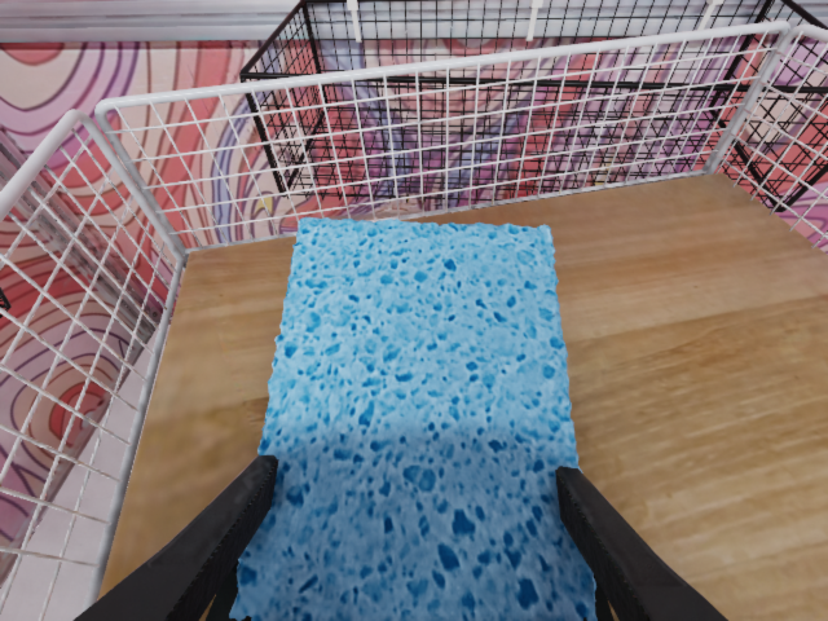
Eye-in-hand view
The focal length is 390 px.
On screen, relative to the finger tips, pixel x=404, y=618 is lower.
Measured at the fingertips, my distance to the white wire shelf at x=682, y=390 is 101 millimeters.
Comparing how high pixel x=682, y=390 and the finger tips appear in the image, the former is higher.
